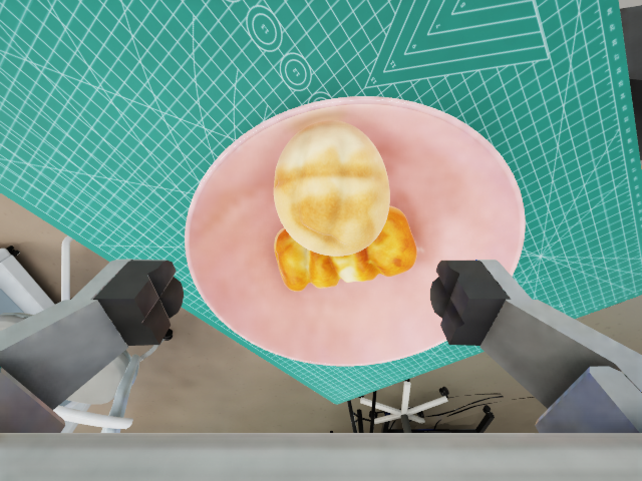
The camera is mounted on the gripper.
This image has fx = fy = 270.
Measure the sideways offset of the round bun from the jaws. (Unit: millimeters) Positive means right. 7
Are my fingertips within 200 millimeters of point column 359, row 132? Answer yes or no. yes
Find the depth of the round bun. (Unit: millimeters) 144
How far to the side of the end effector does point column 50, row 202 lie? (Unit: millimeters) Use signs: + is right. -245
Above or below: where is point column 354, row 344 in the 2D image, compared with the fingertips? below
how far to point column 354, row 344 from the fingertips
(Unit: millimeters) 178
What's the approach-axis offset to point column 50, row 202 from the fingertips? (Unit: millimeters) 162
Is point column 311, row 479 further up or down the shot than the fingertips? down
